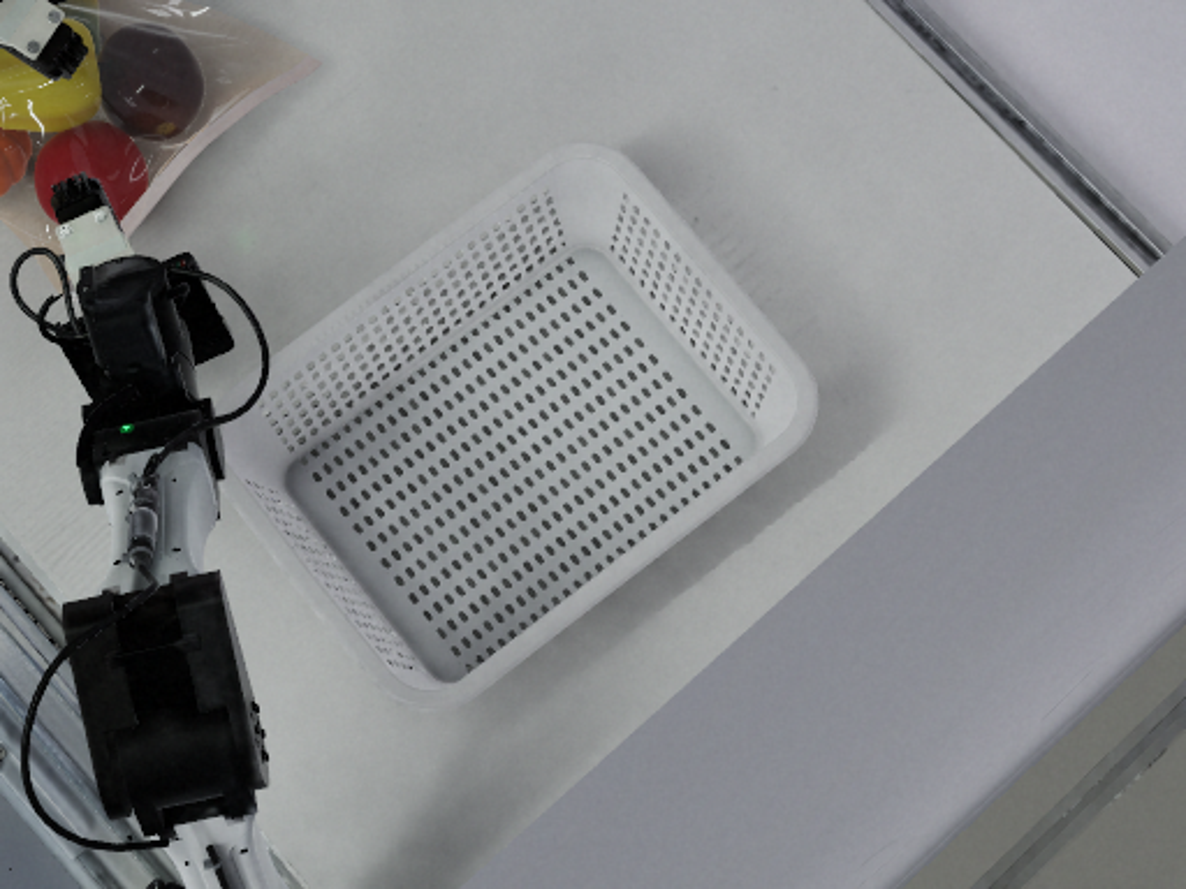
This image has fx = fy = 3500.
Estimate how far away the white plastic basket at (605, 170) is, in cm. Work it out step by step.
Real span ≈ 35.4 cm
Opposite edges: (294, 587), (719, 261)
Span in pixels = √((719 - 294)² + (587 - 261)²) = 536 px
Distance from the camera = focal length × real span / span in pixels = 3500 × 35.4 / 536 = 231.2 cm
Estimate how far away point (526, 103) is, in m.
2.48
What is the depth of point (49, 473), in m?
2.42
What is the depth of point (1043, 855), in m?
2.91
